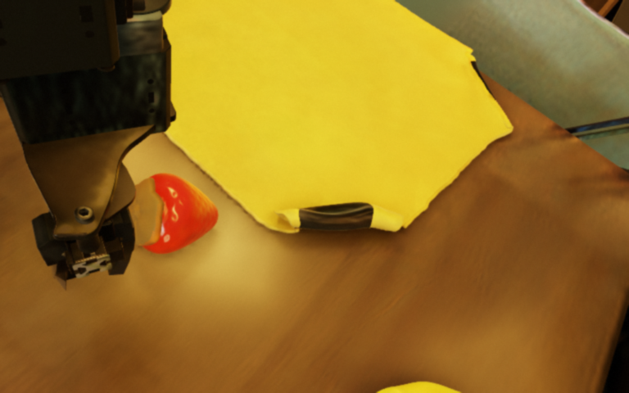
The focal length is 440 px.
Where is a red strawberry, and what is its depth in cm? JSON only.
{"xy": [165, 224], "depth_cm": 21.3}
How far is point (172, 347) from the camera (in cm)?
21.4
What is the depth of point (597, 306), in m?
0.297
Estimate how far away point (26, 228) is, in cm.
22.9
